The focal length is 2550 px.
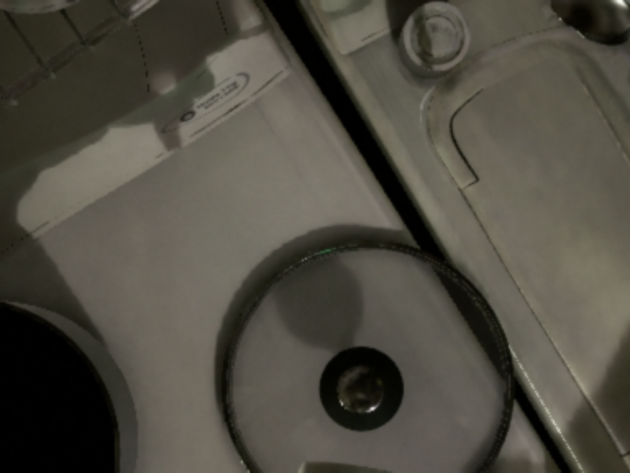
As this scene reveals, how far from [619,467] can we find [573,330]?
9.3 cm

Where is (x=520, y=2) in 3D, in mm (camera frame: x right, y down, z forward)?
(135, -153, 1671)

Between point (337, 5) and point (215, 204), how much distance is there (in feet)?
0.520

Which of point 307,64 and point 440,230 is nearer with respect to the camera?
point 440,230

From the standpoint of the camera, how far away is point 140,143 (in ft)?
5.400

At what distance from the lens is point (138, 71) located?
161.5cm

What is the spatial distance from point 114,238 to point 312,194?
13.4 cm

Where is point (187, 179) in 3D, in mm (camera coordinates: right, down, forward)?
(-84, -37, 1682)

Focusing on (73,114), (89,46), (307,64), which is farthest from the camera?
(307,64)

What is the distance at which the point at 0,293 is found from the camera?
1.685 meters

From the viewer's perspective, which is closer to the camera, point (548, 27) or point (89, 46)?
point (89, 46)

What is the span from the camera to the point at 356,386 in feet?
5.277

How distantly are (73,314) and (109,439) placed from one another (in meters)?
0.086

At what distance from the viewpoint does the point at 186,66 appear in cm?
161.2

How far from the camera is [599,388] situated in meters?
1.652

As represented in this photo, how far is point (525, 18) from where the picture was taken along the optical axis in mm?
1671

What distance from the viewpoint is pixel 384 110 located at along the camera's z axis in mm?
1672
